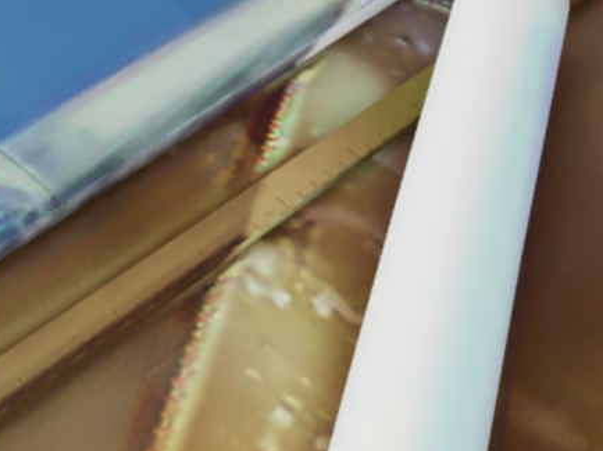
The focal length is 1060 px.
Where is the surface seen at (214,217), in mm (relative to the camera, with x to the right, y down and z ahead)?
(-40, -3, 504)

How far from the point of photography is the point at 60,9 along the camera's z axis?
57.3 cm

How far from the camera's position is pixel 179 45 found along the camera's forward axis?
0.559 metres

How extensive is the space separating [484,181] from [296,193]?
10.4 cm

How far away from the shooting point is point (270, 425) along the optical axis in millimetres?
443

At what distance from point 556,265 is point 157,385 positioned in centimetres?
20.1

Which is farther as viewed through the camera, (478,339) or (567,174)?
(567,174)

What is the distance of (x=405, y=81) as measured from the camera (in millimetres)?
586

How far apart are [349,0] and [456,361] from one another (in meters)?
0.268

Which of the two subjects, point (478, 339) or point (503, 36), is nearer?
point (478, 339)

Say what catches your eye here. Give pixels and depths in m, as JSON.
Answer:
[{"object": "blue folder", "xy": [39, 72], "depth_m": 0.539}]

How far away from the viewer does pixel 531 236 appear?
1.715ft

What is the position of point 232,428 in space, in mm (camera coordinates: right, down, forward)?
(-29, 85, 441)

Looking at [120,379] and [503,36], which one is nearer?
[120,379]

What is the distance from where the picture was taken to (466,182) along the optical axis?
1.465 feet

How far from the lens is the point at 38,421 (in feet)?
1.430

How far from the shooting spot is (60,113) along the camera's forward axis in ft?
1.710

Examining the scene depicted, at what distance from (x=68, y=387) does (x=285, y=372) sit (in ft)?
0.300
